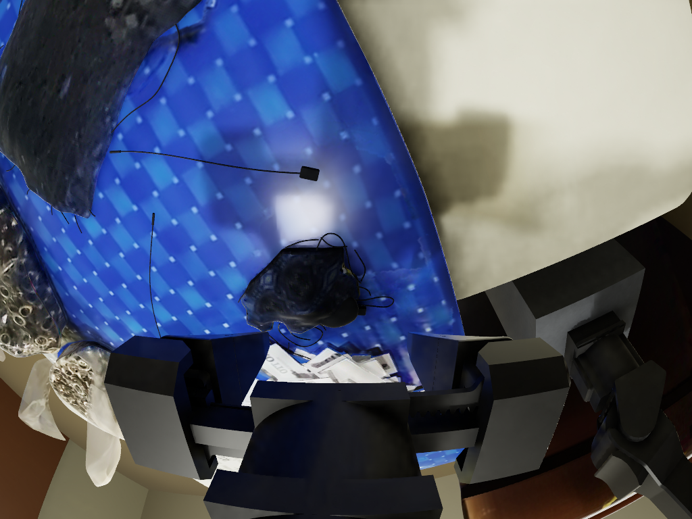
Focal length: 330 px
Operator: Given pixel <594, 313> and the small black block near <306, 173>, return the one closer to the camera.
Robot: The small black block near <306, 173>.
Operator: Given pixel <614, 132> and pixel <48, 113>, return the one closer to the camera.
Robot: Pixel <48, 113>.
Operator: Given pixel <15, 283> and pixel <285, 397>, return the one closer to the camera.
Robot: Pixel <285, 397>.
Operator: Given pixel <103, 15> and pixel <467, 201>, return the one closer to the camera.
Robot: Pixel <103, 15>.
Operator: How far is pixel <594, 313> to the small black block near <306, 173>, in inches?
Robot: ~12.0 inches.
